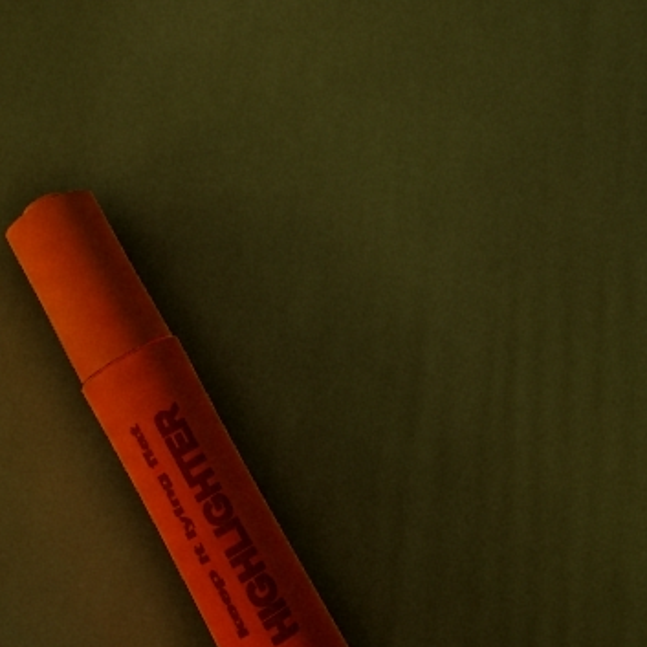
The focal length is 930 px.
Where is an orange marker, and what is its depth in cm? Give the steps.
Position in the image: (178, 466)
Edge pixels: (167, 545), (260, 493)
Span in pixels = sqrt((260 - 167)**2 + (545 - 493)**2) = 107 px
Physical span ~ 1.6 cm
Depth = focal length * physical span / span in pixels = 930 * 1.6 / 107 = 13.9 cm
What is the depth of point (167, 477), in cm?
13.4
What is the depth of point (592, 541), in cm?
15.6
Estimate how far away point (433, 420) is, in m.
0.16
